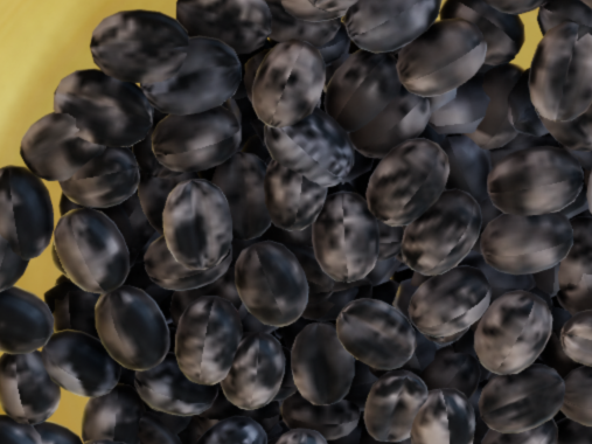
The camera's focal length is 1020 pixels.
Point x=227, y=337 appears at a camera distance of 12 cm.
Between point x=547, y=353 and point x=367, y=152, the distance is 4 cm.
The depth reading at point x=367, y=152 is 12 cm.
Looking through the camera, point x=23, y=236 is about 12 cm away.
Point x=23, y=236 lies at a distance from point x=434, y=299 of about 5 cm.
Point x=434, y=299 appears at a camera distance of 12 cm.
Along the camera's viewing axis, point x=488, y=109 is 12 cm out.
